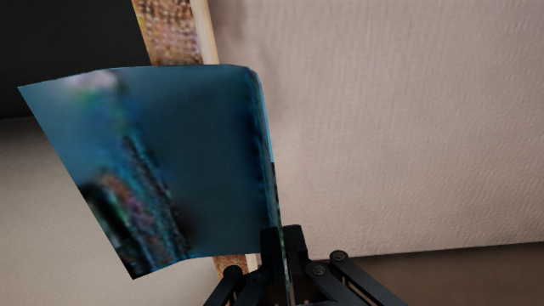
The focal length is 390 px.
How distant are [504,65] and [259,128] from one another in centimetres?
12.5

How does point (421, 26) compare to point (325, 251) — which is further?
point (325, 251)

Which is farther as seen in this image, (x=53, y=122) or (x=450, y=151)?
(x=450, y=151)

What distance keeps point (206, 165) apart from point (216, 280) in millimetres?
145

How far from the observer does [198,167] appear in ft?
0.54

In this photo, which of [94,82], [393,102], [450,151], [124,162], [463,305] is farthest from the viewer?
[463,305]

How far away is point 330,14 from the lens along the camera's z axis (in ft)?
0.54

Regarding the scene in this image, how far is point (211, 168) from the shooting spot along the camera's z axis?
16.6 cm

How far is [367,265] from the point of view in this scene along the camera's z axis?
0.28 m

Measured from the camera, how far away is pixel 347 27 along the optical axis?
169 mm

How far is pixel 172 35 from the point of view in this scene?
0.13m

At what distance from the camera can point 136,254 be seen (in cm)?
18.8

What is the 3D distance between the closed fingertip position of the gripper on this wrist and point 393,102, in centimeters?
8.4

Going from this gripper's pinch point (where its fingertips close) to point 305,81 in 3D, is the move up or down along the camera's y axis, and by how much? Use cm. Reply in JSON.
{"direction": "up", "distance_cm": 6.9}

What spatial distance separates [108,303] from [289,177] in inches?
6.39

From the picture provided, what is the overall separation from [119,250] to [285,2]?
5.28 inches

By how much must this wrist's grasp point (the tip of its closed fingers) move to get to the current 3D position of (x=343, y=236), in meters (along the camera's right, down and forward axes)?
(0.045, 0.022, 0.084)

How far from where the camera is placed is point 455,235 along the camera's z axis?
268 millimetres

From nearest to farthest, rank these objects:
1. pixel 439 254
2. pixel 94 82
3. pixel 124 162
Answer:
1. pixel 94 82
2. pixel 124 162
3. pixel 439 254

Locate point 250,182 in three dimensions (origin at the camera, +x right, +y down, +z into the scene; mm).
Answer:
(-10, 13, 173)

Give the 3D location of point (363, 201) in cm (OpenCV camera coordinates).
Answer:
(5.7, 3.0, 24.2)

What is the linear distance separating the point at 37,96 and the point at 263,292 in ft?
0.33

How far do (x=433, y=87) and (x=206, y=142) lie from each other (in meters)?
0.11

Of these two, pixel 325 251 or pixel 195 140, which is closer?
pixel 195 140

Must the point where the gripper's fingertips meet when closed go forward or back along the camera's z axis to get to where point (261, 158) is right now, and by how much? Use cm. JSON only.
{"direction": "back", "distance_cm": 2.0}

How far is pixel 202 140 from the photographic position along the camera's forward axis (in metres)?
0.16

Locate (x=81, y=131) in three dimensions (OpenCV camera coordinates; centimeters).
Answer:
(-6.8, -0.8, 13.9)
